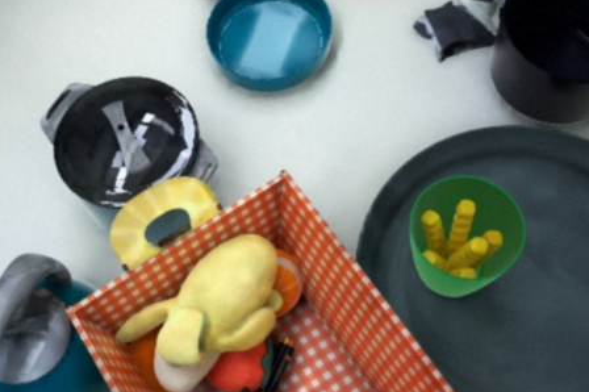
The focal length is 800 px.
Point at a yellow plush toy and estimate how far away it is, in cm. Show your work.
Position in the image: (195, 325)
Edge pixels: (154, 364), (278, 261)
Apparent size = √((278 - 154)² + (364 - 261)²) = 161 px
Physical size ≈ 11.1 cm
Depth = focal length · physical size / apparent size = 800 · 11.1 / 161 = 55.2 cm
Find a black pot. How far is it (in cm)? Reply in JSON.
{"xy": [575, 5], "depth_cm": 69.0}
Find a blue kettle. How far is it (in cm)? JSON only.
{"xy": [79, 371], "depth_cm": 56.6}
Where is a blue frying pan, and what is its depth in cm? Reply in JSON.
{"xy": [258, 46], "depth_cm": 73.9}
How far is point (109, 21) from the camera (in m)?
0.771
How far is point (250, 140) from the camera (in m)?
0.700
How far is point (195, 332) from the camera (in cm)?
52.0
